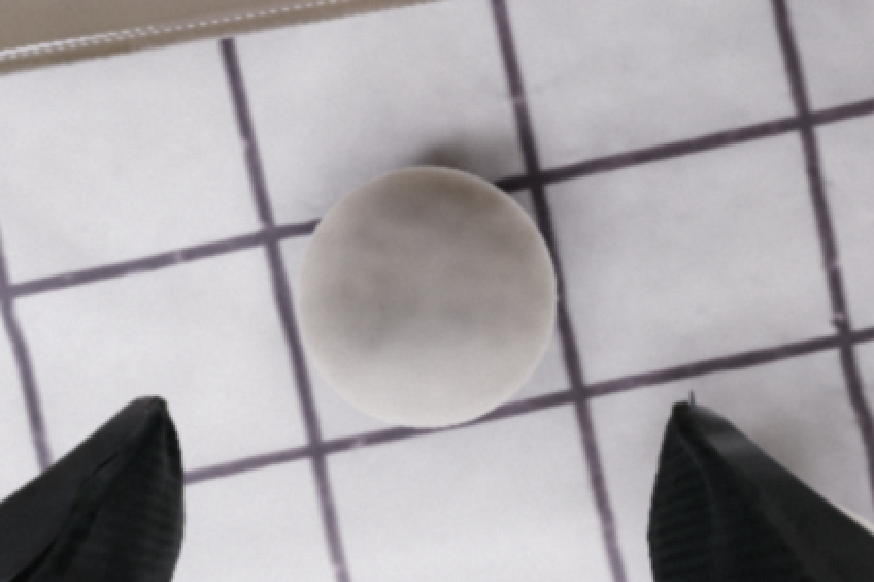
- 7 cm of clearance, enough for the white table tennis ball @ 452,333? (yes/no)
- yes
